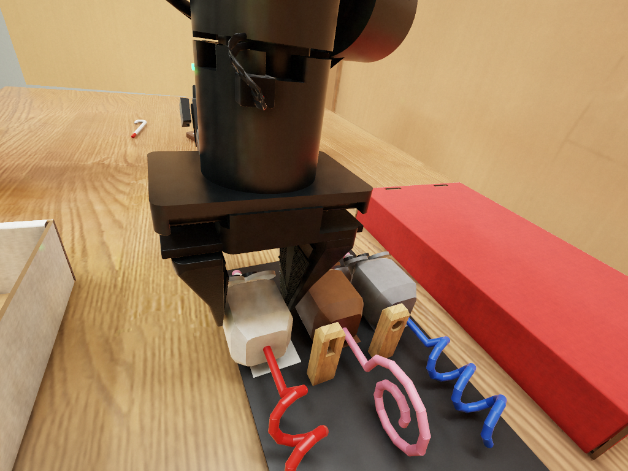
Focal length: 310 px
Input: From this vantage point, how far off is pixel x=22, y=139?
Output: Close to 48.7 cm.
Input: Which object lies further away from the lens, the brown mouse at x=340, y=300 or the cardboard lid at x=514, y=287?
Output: The farther one is the cardboard lid.
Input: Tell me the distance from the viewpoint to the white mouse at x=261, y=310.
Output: Approximately 19.1 cm.
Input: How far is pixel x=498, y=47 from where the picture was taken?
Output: It's about 48.3 cm away.
